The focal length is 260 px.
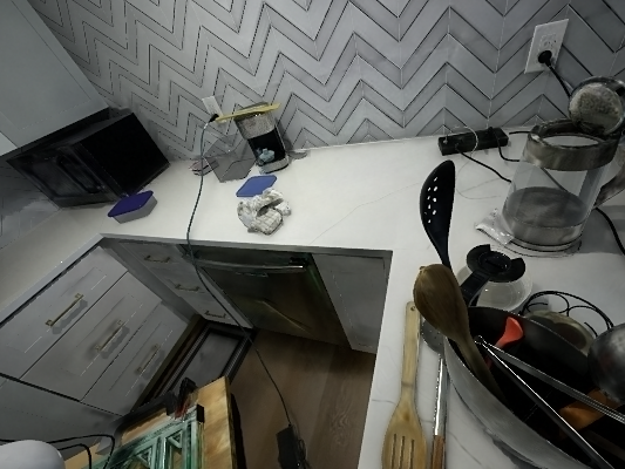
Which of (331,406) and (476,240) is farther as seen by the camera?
(331,406)

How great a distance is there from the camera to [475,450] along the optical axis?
1.191 ft

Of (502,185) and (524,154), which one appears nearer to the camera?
(524,154)

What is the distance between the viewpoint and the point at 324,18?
0.897 metres

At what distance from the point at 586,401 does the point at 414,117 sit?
3.270 feet

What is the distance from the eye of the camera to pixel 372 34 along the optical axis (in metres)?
0.880

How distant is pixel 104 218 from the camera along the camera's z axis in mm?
1360

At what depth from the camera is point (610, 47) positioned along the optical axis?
0.697 meters

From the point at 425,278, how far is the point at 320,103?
3.401 feet

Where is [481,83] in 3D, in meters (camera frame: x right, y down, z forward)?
(0.585, -0.519, 0.863)

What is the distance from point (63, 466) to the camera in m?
0.372

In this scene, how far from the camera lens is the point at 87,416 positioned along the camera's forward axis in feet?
4.159

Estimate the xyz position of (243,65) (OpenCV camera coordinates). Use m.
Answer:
(-0.285, -0.712, 1.113)

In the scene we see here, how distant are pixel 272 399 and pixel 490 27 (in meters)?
1.779

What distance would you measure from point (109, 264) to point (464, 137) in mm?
1649

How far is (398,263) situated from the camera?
2.100ft

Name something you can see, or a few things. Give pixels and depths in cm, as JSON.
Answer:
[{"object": "transparent container", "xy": [551, 216], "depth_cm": 48.8}, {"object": "wooden spoon", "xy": [439, 300], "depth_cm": 27.8}]

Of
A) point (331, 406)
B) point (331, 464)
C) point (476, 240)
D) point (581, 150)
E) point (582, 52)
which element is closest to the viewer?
point (581, 150)
